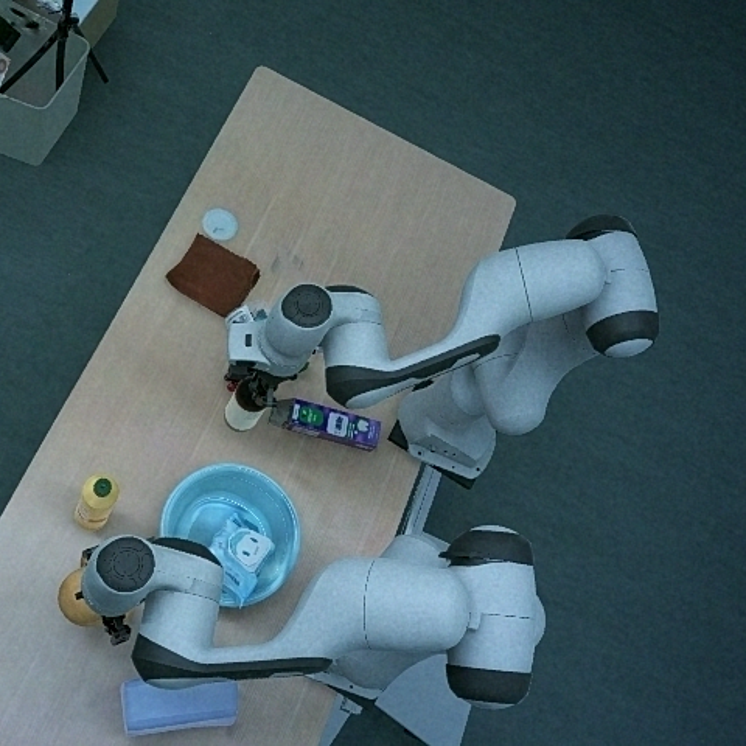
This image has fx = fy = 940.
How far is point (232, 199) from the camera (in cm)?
207.1
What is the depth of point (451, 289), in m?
2.142
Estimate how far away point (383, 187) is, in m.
2.193
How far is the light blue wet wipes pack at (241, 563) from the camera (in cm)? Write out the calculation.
True size ~ 10.3 cm
Endpoints: (213, 542), (258, 576)
Size in pixels = sqrt((258 - 213)**2 + (576 - 542)**2) = 56 px
Depth = focal length * true size / size in pixels = 940 * 10.3 / 56 = 172.9 cm
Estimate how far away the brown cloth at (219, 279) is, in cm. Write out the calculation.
True size ~ 15.5 cm
Endpoints: (183, 258), (246, 295)
Size in pixels = sqrt((246 - 183)**2 + (295 - 258)**2) = 73 px
Depth = focal length * true size / size in pixels = 940 * 15.5 / 73 = 199.6 cm
